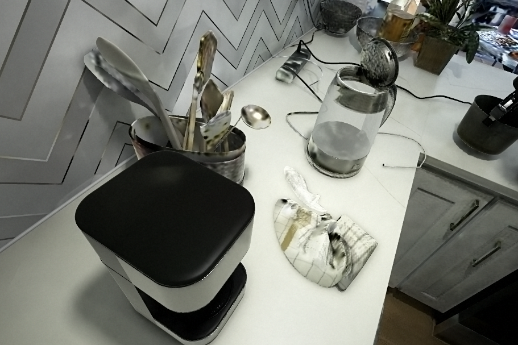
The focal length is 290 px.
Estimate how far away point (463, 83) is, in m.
1.252
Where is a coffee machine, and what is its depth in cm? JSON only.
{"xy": [168, 202], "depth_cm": 32.5}
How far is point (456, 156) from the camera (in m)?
0.889
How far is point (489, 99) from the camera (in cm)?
90.1
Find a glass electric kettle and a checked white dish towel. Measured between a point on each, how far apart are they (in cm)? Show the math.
Glass electric kettle: pixel (342, 109), depth ≈ 61.9 cm
Checked white dish towel: pixel (332, 263), depth ≈ 56.0 cm
Gap across the image ≈ 31.3 cm
Depth gap = 61.9 − 56.0 = 5.9 cm
Total distance = √(gap across the image² + depth gap²) = √(31.3² + 5.9²) = 31.9 cm
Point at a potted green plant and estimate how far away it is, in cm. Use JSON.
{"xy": [434, 39], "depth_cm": 118.3}
